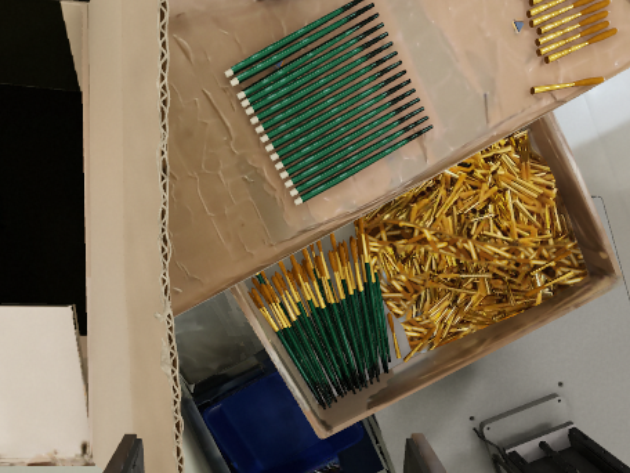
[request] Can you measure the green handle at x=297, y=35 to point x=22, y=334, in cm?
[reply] 29.9cm
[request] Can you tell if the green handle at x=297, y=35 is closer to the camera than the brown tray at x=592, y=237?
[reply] yes
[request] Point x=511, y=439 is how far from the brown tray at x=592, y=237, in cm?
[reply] 52.5cm
